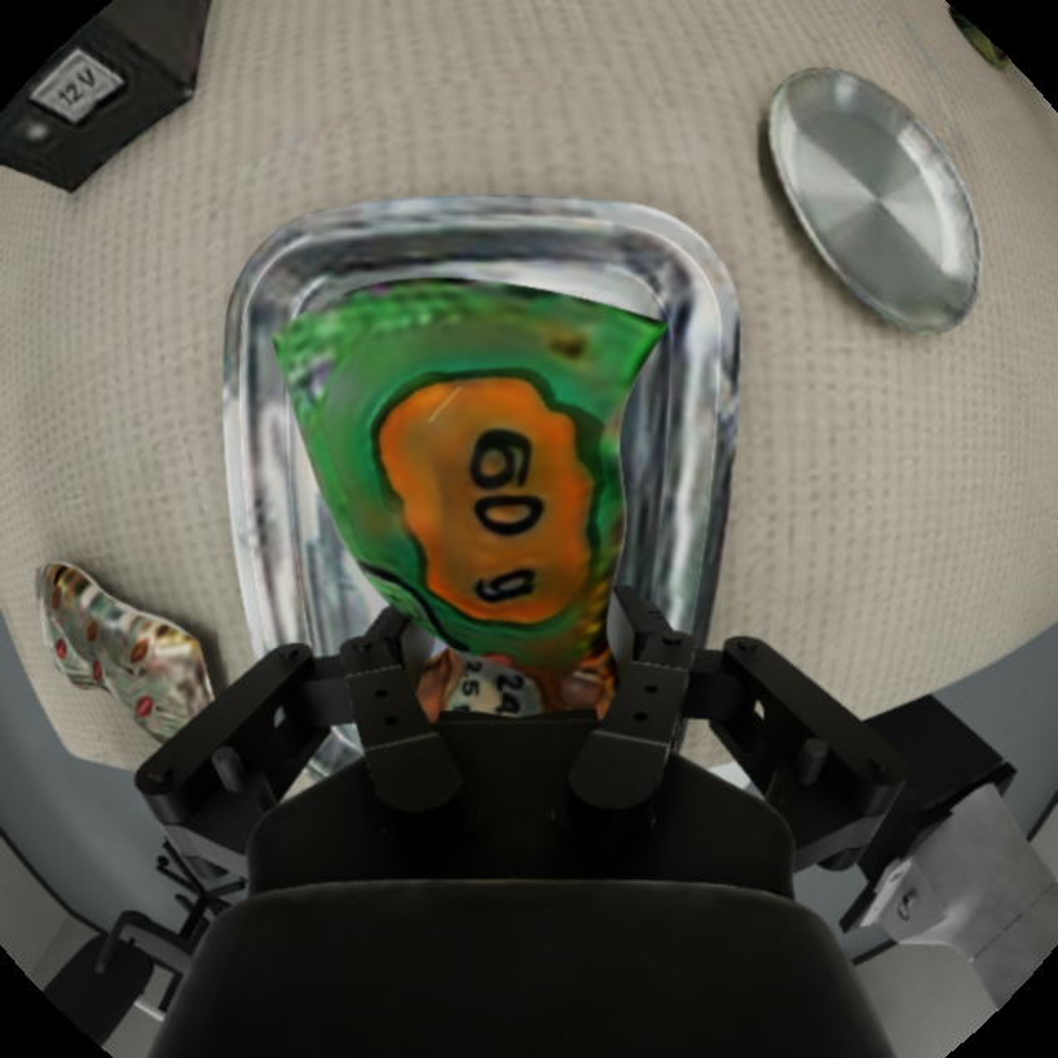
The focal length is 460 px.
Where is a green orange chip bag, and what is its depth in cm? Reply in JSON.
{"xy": [509, 476], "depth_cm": 10.3}
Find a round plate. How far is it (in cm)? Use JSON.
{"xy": [873, 228], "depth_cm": 14.4}
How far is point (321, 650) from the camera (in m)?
0.195
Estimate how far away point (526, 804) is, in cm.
6.1
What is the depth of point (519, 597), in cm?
11.4
